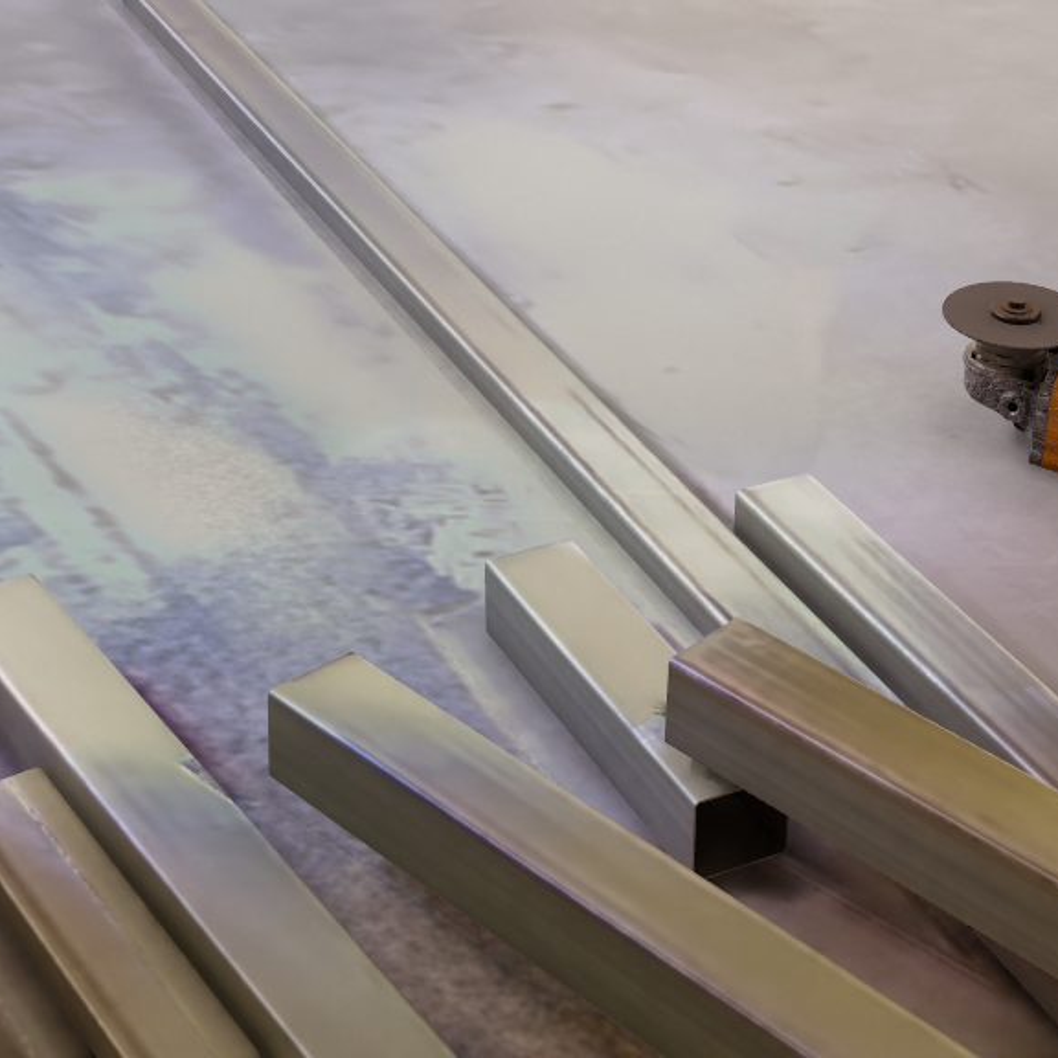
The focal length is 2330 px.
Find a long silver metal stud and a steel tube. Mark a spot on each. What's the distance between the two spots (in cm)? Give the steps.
Long silver metal stud: pixel (528, 392), depth ≈ 141.4 cm
Steel tube: pixel (346, 717), depth ≈ 101.9 cm
Gap across the image ≈ 17.9 cm
Depth gap = 141.4 - 101.9 = 39.5 cm
Distance = sqrt(gap across the image^2 + depth gap^2) = sqrt(17.9^2 + 39.5^2) = 43.4 cm
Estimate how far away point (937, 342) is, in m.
1.528
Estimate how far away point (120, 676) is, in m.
1.115
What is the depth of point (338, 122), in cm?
184.6
